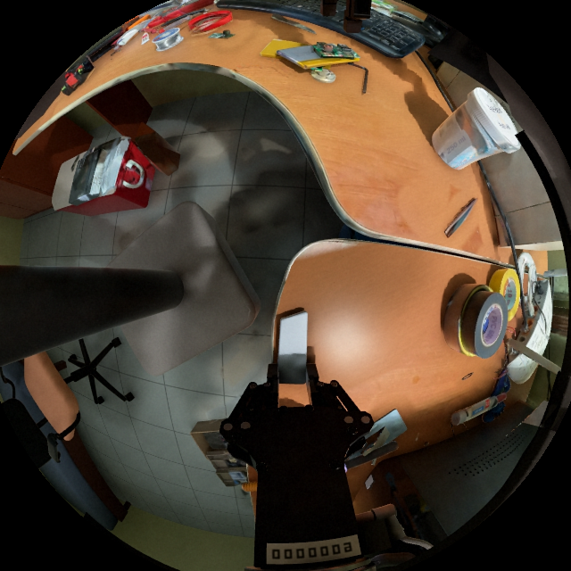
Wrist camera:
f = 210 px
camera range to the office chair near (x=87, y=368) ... 75.6 cm
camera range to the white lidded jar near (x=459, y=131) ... 12.8 cm
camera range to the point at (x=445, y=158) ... 17.4 cm
